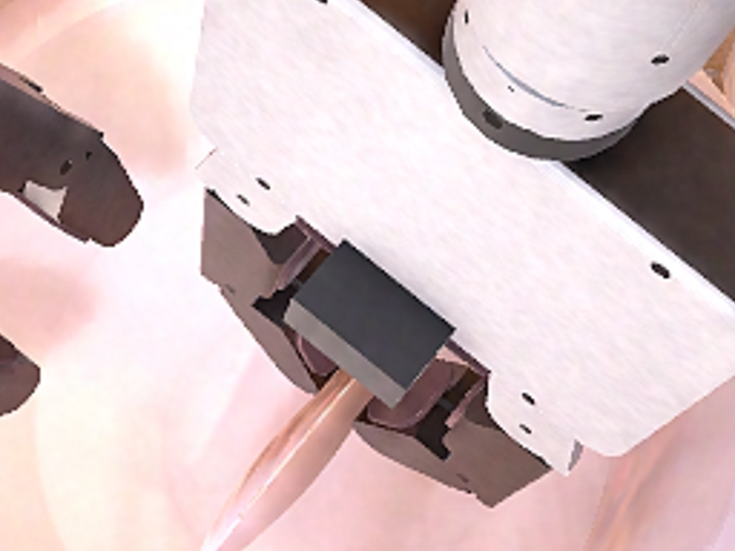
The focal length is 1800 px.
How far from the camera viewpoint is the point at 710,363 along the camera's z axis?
1.338ft

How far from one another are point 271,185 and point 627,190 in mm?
142

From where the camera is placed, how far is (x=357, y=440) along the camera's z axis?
2.484ft

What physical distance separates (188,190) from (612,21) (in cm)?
46.1

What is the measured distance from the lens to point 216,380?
2.519 feet

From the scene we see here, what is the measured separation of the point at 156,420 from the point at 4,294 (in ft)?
0.289

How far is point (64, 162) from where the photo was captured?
55.6 cm

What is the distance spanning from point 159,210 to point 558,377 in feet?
1.055

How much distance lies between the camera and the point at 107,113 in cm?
72.3

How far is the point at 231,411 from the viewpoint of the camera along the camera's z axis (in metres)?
0.763

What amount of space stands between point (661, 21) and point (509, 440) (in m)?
0.249

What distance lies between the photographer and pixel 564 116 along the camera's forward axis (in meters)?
0.365

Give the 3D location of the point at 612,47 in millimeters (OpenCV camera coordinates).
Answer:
(44, -41, 326)

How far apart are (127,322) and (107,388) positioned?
29 mm

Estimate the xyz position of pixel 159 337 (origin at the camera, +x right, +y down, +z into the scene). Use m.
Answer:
(-0.088, 0.026, 0.763)

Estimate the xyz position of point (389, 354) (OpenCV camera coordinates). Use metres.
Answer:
(0.006, 0.022, 0.491)

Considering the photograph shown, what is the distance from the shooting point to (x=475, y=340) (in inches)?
19.42

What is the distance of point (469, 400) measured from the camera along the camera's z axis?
0.569 meters
